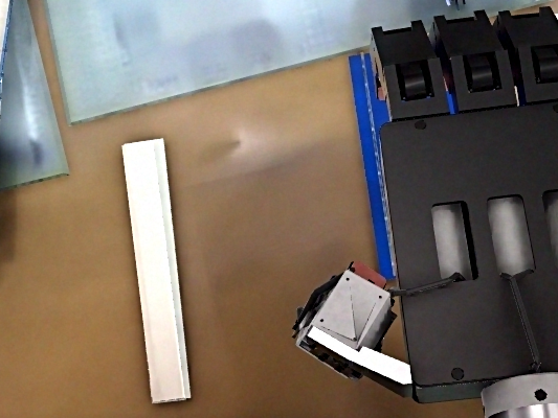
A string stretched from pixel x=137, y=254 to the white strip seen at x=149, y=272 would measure 1.5 cm.
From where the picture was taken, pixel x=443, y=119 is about 49.5 cm away.
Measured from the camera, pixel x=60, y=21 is 73.8 cm away.
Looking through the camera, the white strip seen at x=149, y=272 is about 70.8 cm away.
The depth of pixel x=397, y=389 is 45.4 cm.
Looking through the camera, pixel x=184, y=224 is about 71.4 cm away.
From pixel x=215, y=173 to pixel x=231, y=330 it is 10.9 cm.
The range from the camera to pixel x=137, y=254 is 71.0 cm.
